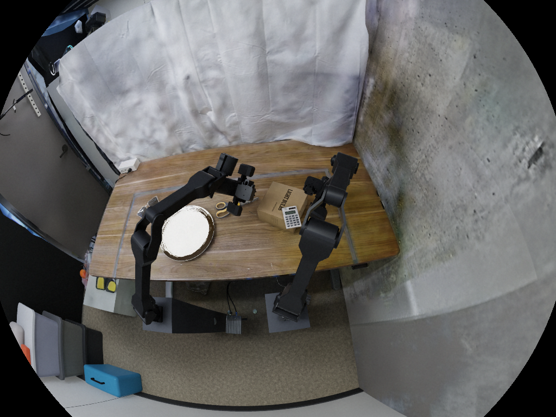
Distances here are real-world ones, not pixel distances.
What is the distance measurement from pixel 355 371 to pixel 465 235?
4.389 ft

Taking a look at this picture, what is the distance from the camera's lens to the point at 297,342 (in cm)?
124.6

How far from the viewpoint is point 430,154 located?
1.678 ft

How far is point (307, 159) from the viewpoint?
101.5cm

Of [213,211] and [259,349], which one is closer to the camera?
[213,211]

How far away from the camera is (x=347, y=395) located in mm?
917

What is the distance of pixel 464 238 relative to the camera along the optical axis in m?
0.394

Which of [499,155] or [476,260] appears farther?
[476,260]

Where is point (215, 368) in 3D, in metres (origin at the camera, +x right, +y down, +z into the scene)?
(-0.463, 1.194, 1.119)

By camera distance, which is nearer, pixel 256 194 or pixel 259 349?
pixel 256 194

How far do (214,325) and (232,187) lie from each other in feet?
2.946

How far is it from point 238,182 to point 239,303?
112.3cm

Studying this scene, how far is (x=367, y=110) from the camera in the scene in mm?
860

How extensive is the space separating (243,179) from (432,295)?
0.805 meters

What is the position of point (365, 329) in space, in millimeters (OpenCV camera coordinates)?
(552, 766, 1038)

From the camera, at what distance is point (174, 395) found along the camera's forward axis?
94.8cm

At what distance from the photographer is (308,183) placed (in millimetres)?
644

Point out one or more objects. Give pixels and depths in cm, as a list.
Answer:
- cardboard packing box [285,194]: 78.5 cm
- white calculator [291,214]: 72.7 cm
